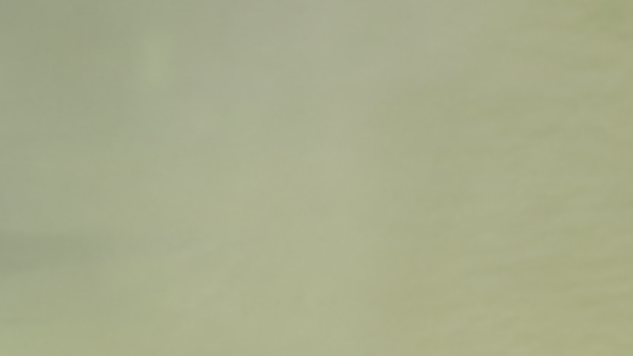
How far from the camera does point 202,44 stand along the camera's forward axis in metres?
0.237

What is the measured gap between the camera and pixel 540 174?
0.290 metres

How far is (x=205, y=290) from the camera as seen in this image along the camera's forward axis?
0.276 m

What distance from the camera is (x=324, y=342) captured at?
0.300 metres

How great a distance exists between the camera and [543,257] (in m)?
0.309

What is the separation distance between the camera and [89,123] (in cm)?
24.0

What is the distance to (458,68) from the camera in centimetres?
26.2

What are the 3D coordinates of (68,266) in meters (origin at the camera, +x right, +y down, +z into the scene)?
(-0.069, 0.025, 0.259)

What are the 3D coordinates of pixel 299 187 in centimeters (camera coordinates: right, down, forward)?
(-0.5, 0.3, 26.7)

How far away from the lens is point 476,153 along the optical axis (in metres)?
0.279

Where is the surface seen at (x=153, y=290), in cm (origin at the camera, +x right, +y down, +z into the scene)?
(-4.8, 3.3, 27.1)

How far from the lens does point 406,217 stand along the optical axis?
284 millimetres

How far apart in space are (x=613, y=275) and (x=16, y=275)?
0.201 meters
